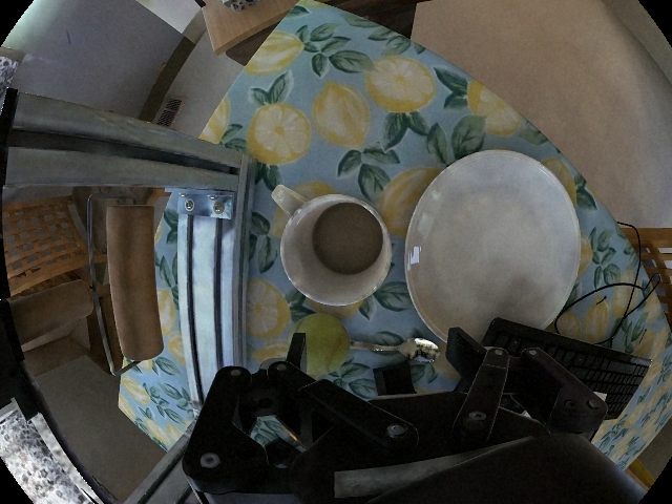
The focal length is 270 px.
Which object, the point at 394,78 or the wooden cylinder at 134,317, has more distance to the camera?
The point at 394,78.

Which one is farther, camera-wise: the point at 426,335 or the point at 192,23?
The point at 192,23.

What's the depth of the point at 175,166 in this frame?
Approximately 16.2 centimetres.

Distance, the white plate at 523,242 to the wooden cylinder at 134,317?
Approximately 37.6 centimetres.

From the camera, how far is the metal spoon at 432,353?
Approximately 28.5 centimetres.

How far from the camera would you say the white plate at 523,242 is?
Approximately 25.5 centimetres.

